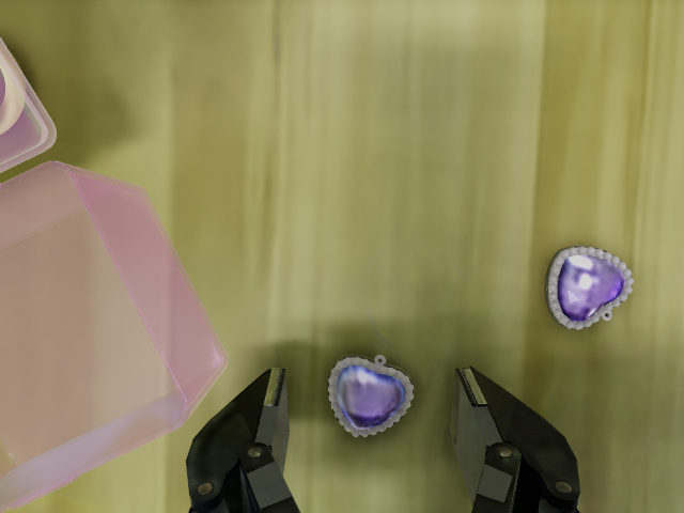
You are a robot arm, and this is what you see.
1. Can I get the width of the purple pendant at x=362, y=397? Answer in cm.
3.3 centimeters.
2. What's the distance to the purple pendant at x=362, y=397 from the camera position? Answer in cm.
18.0 centimeters.
